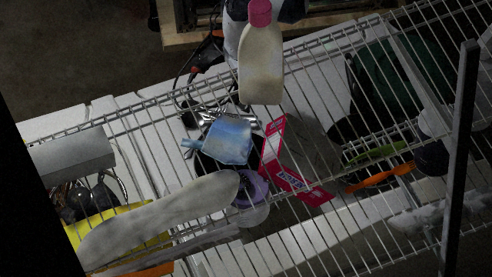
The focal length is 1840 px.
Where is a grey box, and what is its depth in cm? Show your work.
Location: (54, 162)
Endpoints: (65, 136), (79, 178)
Span in pixels = √((79 − 65)² + (178 − 136)²) = 44 px
True span ≈ 7.8 cm
Distance = focal length × true span / span in pixels = 1840 × 7.8 / 44 = 326.2 cm
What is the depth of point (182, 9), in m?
4.512
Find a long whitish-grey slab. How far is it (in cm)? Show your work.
Location: (209, 190)
Endpoints: (151, 202), (165, 231)
Span in pixels = √((165 − 151)² + (231 − 202)²) = 32 px
True span ≈ 5.9 cm
Distance = focal length × true span / span in pixels = 1840 × 5.9 / 32 = 339.2 cm
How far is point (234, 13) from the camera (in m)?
3.814
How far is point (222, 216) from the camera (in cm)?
354.3
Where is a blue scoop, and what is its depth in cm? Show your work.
Location: (228, 146)
Endpoints: (214, 158), (222, 114)
Span in pixels = √((222 − 214)² + (158 − 114)²) = 45 px
True span ≈ 7.9 cm
Distance = focal length × true span / span in pixels = 1840 × 7.9 / 45 = 323.0 cm
